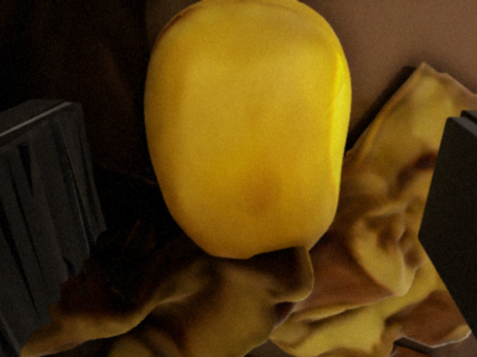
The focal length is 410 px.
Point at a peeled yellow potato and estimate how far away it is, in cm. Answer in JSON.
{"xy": [215, 83], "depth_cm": 8.5}
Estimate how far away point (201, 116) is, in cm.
8.8
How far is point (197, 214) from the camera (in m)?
0.102
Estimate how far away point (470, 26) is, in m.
0.109
